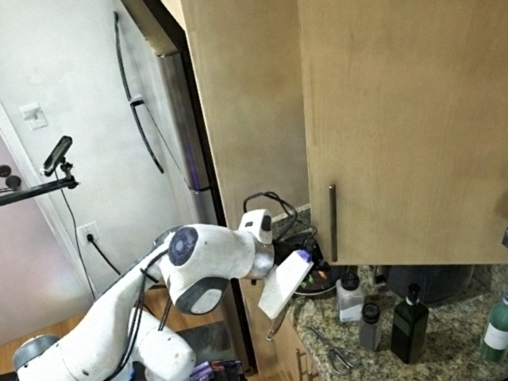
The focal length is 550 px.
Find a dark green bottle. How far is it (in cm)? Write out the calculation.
Pixel: (414, 312)
Endpoints: (392, 328), (426, 333)
Size in pixels = √((426 - 392)² + (333 - 328)²) = 34 px
True size ≈ 9.4 cm
Depth = focal length · true size / size in pixels = 550 · 9.4 / 34 = 152.1 cm
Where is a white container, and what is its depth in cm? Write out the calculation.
Pixel: (352, 290)
Endpoints: (336, 297), (364, 296)
Size in pixels = √((364 - 336)² + (297 - 296)²) = 28 px
True size ≈ 8.4 cm
Depth = focal length · true size / size in pixels = 550 · 8.4 / 28 = 165.0 cm
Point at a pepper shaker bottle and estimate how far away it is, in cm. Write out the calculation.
Pixel: (365, 340)
Endpoints: (358, 333), (380, 333)
Size in pixels = 380 - 358 = 22 px
True size ≈ 6.6 cm
Depth = focal length · true size / size in pixels = 550 · 6.6 / 22 = 165.0 cm
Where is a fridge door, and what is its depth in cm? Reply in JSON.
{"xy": [168, 79], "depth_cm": 149.5}
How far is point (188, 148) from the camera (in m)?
1.658
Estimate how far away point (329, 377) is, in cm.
159.9
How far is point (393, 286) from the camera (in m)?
1.734
